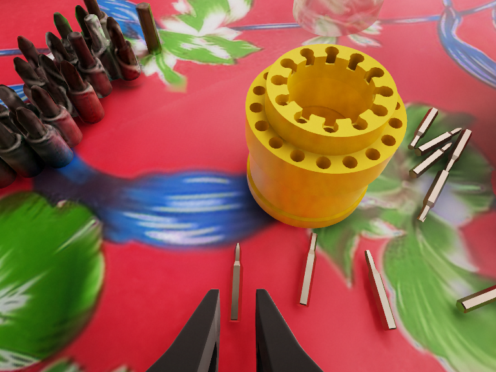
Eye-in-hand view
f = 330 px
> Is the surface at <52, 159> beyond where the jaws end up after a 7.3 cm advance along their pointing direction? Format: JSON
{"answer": false}
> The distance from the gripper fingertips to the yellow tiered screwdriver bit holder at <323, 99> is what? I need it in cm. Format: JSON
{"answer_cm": 7.7}
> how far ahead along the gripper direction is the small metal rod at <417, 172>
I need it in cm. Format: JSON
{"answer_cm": 4.5}
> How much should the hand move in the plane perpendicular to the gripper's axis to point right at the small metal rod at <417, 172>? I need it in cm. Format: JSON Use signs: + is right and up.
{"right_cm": 7.4, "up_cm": 2.6}
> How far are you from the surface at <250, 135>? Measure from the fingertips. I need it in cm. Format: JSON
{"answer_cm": 5.4}
